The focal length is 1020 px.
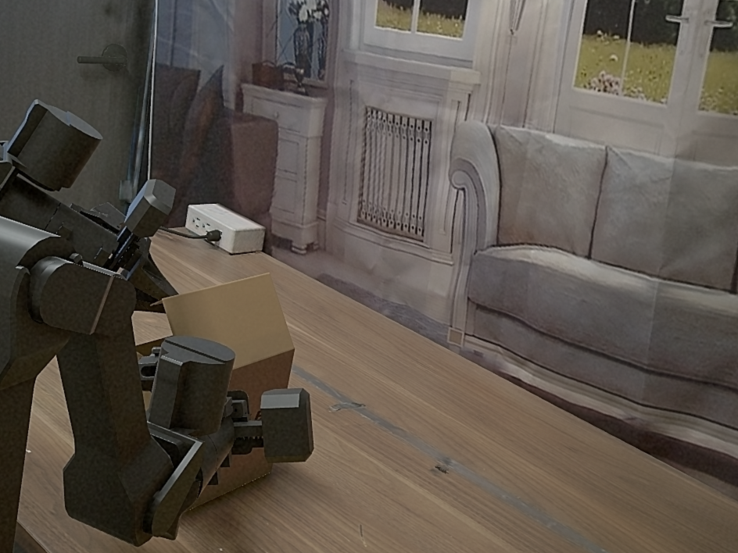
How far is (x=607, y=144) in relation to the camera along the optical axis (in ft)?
4.242

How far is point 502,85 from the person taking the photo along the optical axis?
141.5cm

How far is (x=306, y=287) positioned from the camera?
66.31 inches

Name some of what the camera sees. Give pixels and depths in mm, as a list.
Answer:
- white power outlet box (252, 233): 1781 mm

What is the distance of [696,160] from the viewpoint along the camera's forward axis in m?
1.206

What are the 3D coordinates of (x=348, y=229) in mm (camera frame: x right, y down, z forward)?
(-34, -77, 1661)

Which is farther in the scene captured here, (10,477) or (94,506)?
(94,506)

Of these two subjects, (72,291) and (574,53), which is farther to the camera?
(574,53)

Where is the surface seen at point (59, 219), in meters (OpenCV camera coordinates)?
(-0.285, -0.052, 0.940)

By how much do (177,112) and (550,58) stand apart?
0.823 m

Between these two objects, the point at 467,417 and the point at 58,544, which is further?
the point at 467,417

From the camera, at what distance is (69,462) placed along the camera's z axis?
708mm

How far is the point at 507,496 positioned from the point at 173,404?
53.0 cm

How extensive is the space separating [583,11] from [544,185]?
0.234 metres

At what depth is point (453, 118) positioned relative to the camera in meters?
1.474

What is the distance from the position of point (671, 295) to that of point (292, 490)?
0.528 metres

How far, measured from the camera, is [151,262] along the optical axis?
0.998m

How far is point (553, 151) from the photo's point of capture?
1.375 meters
